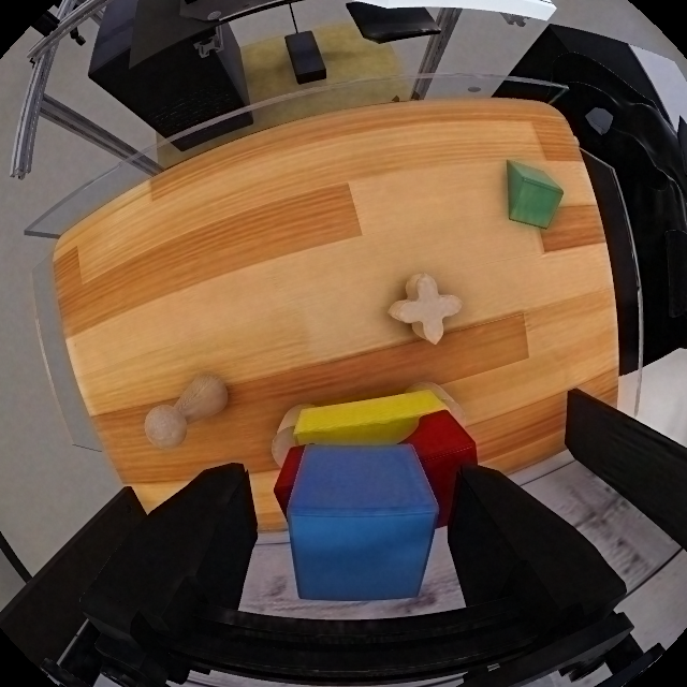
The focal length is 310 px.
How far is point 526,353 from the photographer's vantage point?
164 mm

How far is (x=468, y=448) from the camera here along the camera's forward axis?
78 mm

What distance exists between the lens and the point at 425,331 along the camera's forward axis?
0.448 ft

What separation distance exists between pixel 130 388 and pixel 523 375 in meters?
0.252

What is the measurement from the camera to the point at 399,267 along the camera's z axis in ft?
0.515

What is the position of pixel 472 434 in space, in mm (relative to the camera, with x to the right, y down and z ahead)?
(79, 56, 172)

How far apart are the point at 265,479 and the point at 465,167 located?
223mm

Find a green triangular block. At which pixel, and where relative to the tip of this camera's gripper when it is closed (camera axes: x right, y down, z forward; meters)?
(524, 204), offset (0.100, -0.121, 0.068)

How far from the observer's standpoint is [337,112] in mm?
143

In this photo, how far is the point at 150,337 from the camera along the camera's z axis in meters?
0.163

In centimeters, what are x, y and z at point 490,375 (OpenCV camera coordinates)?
(8.6, 1.9, 16.6)

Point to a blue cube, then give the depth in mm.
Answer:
[373,525], 50 mm

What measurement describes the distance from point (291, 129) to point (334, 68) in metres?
0.534

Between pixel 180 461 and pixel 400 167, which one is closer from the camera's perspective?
pixel 400 167

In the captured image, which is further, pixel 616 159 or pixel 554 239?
pixel 616 159

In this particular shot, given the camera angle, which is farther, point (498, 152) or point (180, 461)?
point (180, 461)

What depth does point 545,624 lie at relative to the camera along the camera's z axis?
0.025 m

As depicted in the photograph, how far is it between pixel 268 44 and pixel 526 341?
763 mm

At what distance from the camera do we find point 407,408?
11.7 cm

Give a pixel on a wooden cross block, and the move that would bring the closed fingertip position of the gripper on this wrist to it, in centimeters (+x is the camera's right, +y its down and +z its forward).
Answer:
(427,312), offset (3.6, -5.7, 6.2)
